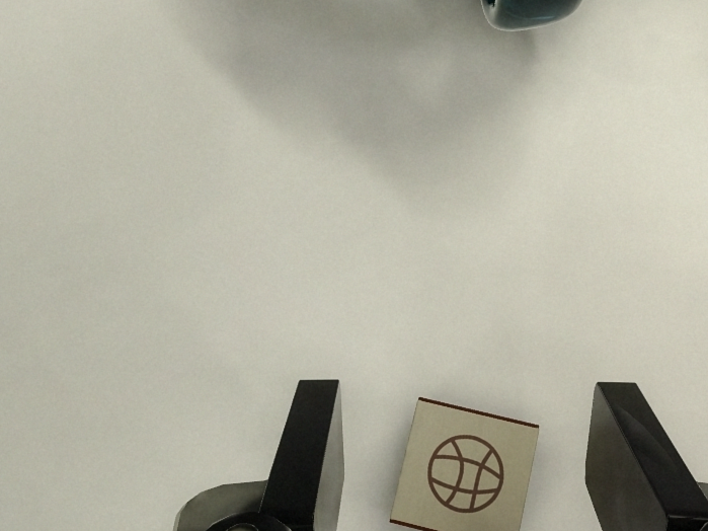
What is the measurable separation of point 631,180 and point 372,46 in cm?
9.1

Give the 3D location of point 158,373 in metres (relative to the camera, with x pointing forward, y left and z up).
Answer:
(0.207, 0.055, -0.031)

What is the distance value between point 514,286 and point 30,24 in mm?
177

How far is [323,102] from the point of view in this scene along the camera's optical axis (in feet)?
0.741

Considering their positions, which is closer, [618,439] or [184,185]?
[618,439]

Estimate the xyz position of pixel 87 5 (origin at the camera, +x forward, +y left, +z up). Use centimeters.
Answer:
(24.5, 8.6, 8.4)

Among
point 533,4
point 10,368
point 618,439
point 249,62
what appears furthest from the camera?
point 249,62

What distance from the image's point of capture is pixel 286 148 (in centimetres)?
22.3

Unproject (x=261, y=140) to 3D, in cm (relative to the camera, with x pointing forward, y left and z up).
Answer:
(22.4, 2.8, 3.8)

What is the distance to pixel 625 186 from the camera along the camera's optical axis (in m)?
0.208

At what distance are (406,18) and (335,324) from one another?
0.102 meters

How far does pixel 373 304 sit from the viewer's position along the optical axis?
8.09 inches

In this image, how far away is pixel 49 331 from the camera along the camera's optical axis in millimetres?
214

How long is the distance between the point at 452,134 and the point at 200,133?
3.06 inches

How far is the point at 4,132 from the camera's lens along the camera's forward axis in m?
0.234

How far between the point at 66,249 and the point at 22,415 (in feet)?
0.163

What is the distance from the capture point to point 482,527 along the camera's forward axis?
0.515ft

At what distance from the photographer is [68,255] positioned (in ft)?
0.721

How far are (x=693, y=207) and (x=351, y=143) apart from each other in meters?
0.104

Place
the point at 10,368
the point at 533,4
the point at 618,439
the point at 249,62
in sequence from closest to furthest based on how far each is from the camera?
the point at 618,439 → the point at 533,4 → the point at 10,368 → the point at 249,62

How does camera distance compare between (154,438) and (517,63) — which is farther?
(517,63)

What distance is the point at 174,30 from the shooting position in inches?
9.40
